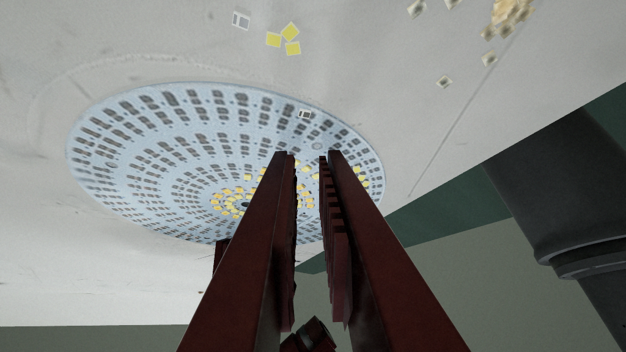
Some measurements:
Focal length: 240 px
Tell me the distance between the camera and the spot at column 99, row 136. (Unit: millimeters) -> 79 mm.
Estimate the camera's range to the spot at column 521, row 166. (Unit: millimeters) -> 368 mm.
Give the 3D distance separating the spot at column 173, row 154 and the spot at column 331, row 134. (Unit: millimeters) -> 59 mm.
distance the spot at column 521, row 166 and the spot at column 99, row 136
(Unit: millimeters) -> 491 mm.
